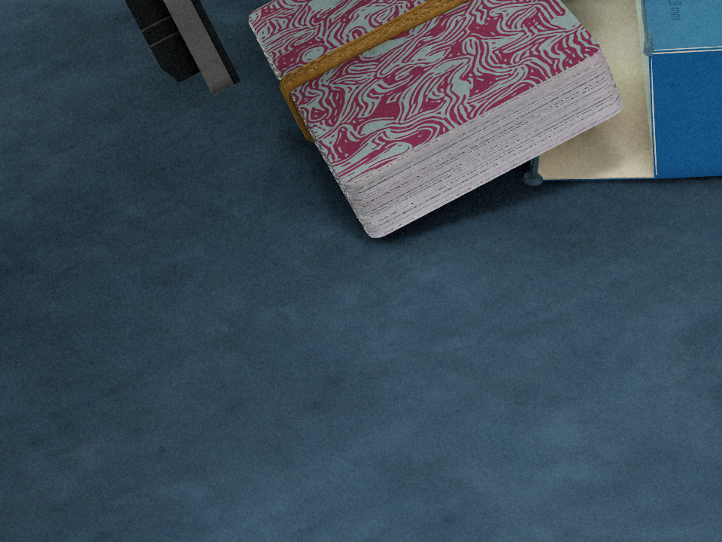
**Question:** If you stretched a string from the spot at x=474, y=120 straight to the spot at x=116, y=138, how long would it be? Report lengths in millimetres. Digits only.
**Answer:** 97

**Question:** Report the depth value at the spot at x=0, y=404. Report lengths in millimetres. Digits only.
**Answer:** 440

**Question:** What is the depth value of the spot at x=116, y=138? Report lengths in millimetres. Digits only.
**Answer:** 524

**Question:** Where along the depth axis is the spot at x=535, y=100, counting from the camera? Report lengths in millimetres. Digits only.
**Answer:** 466

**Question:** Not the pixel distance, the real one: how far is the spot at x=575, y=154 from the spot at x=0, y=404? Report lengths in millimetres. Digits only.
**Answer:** 135

